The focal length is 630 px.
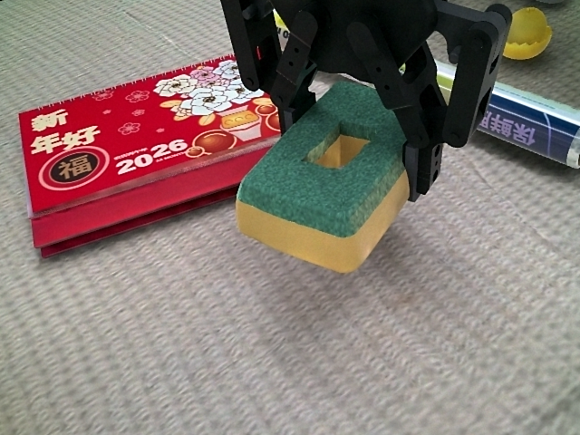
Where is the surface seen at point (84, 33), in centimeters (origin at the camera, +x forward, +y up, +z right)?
(63.4, 18.4, -20.5)

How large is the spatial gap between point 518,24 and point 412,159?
255 millimetres

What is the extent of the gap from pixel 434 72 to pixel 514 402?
16.2 cm

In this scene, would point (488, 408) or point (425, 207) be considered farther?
point (425, 207)

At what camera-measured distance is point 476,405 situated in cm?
30.2

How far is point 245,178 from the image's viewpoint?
1.014ft

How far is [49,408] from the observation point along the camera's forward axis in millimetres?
325

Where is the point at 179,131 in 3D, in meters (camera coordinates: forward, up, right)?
(0.458, 0.062, -0.080)

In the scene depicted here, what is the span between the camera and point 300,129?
0.334 meters

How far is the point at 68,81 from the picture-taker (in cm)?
56.9

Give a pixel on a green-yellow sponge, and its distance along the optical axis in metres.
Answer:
(327, 224), 0.288 metres

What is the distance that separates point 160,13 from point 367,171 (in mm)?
431

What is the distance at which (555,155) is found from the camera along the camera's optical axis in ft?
1.336

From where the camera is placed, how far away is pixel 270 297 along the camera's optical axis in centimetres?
36.4

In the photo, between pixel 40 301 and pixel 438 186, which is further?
pixel 438 186

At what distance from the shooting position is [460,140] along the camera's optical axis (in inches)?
11.24

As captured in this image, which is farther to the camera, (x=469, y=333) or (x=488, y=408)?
(x=469, y=333)

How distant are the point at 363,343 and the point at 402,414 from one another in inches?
1.75
